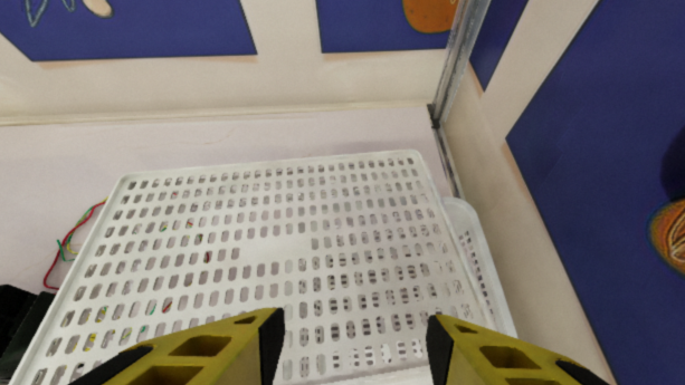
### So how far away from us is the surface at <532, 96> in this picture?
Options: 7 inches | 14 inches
14 inches

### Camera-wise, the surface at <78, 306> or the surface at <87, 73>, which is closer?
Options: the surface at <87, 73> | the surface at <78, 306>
the surface at <78, 306>

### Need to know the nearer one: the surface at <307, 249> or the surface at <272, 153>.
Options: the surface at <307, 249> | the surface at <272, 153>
the surface at <307, 249>

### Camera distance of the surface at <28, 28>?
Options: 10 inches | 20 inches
20 inches

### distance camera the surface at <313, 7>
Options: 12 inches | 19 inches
19 inches

